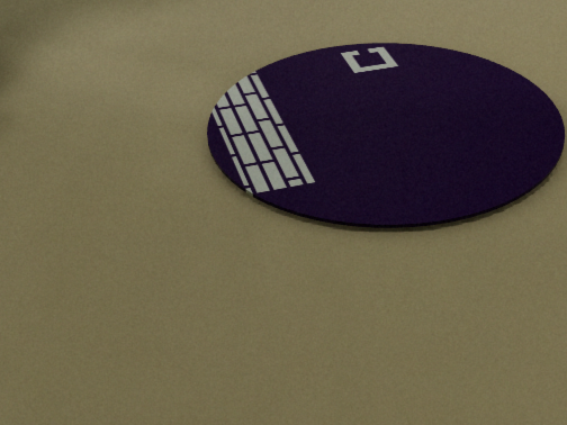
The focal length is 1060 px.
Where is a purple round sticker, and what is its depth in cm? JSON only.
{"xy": [366, 116], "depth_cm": 35.7}
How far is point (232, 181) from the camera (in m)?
0.33
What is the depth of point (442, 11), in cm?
43.3
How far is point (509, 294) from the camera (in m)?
0.28
